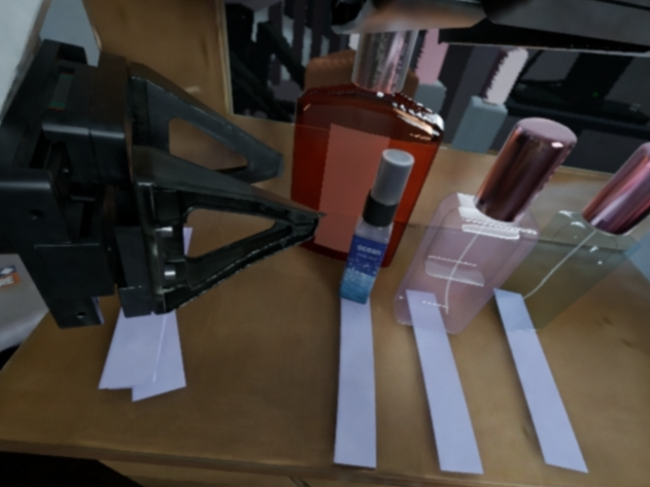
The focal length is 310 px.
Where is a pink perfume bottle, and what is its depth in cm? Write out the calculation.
Position in the image: (463, 271)
Opposite edges: (419, 244), (503, 284)
Size in pixels = sqrt((503 - 419)^2 + (284 - 244)^2) = 93 px
Real size ≈ 4.0 cm
Distance = focal length * real size / size in pixels = 310 * 4.0 / 93 = 13.3 cm
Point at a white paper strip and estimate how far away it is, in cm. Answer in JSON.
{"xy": [349, 419], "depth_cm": 13.4}
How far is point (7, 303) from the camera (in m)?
0.629
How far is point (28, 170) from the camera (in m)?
0.072
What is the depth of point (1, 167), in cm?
7.0
